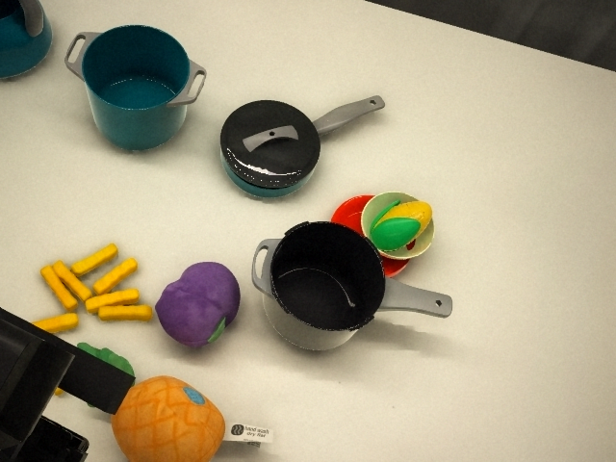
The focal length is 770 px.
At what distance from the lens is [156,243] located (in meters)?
0.816

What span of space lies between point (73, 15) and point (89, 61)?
142 millimetres

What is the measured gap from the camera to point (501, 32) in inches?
48.80

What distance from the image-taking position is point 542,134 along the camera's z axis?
96.4 centimetres

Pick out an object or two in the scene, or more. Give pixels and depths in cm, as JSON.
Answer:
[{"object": "purple plush vegetable", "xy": [212, 283], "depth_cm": 73.6}, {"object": "toy food", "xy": [392, 227], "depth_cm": 80.5}, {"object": "teal pot", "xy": [127, 100], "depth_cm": 89.0}, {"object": "black saucepan", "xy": [315, 309], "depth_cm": 80.5}]

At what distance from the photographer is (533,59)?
1.020 metres

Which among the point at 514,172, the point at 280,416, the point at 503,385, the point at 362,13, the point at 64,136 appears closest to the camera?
the point at 280,416

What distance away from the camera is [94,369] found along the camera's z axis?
0.449 metres

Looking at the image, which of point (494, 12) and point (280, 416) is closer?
point (280, 416)

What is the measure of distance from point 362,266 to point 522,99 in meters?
0.358

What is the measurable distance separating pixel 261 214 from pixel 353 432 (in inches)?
10.06

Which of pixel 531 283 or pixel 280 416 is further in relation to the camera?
pixel 531 283

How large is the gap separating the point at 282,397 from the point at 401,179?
0.297m

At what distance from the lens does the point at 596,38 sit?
47.06 inches

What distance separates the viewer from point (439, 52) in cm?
100.0

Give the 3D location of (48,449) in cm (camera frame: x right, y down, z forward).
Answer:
(-15.9, 13.3, 47.1)

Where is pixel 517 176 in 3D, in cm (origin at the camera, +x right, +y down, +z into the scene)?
(25.2, -6.6, 92.8)

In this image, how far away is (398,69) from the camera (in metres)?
0.976
